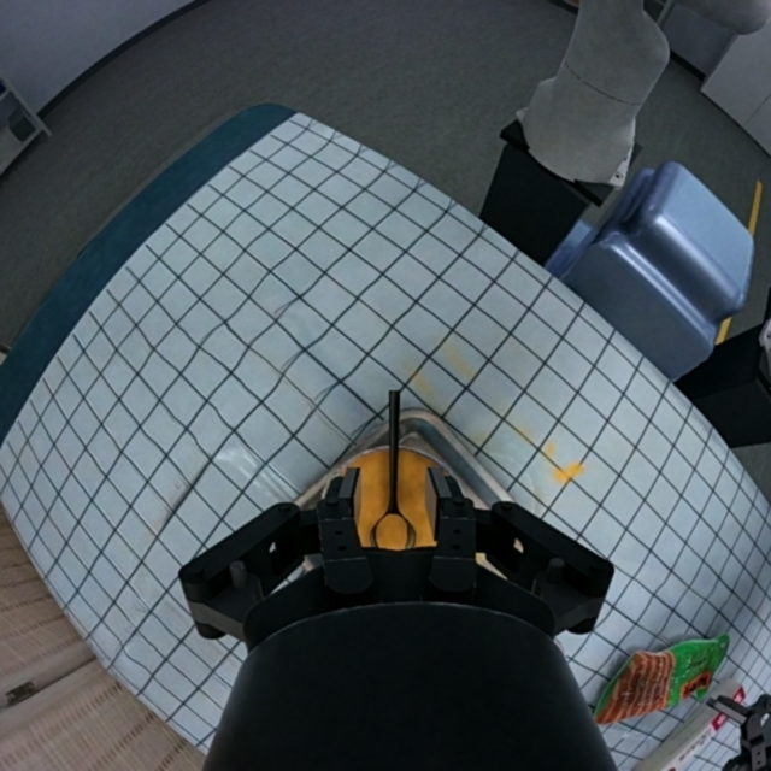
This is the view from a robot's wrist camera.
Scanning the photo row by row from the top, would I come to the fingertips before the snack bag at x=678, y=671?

yes

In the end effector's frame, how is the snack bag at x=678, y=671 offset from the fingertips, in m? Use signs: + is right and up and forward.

[0.324, -0.276, 0.018]

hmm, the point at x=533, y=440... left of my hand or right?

right

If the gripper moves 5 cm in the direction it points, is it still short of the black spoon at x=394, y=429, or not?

yes

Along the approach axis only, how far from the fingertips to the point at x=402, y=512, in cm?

9.9

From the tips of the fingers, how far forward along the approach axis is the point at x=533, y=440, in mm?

166

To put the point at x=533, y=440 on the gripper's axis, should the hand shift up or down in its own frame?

down

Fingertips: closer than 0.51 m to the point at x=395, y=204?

yes

